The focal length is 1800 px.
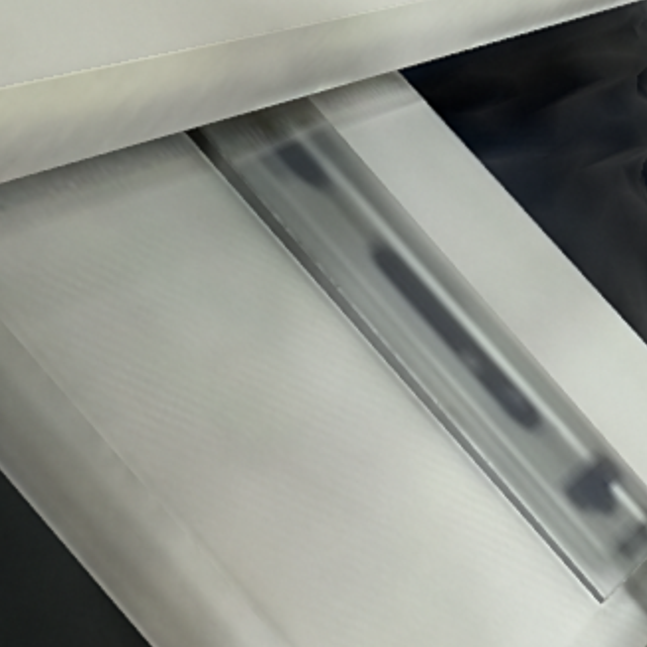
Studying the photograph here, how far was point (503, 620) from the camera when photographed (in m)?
0.262

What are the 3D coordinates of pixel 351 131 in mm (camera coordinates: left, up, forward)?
(-5, 36, 345)

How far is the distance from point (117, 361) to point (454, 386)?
0.075m

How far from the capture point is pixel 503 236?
1.191 feet

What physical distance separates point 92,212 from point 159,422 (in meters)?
0.039

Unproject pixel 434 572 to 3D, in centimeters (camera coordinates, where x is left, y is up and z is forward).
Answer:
(-1.6, -3.6, 25.7)

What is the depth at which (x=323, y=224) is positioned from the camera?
0.979 feet

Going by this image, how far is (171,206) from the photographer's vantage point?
276mm

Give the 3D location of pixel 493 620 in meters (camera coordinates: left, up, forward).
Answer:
(-0.025, -0.043, 0.260)

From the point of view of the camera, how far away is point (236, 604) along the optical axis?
0.221 m

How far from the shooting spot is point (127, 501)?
0.736 ft

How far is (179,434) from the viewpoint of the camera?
0.235 meters

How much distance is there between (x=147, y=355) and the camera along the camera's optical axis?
24.3cm

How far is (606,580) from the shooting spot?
28.8 cm
